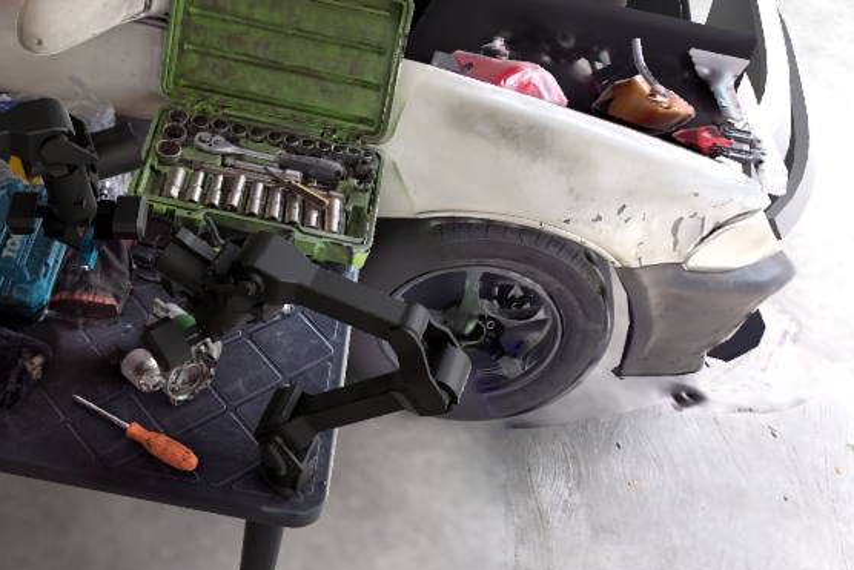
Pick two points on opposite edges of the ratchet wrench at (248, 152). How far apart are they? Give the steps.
True size ≈ 25.5 cm
Edges: (195, 140), (345, 175)
Size in pixels = √((345 − 195)² + (175 − 140)²) = 154 px
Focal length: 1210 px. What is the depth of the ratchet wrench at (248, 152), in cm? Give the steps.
Distance from the camera = focal length × true size / size in pixels = 1210 × 25.5 / 154 = 200.4 cm
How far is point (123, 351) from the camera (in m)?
1.731
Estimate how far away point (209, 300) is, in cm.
145.1
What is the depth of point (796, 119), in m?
2.756
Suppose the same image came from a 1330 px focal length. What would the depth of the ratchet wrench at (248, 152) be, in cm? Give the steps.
Distance from the camera = focal length × true size / size in pixels = 1330 × 25.5 / 154 = 220.2 cm
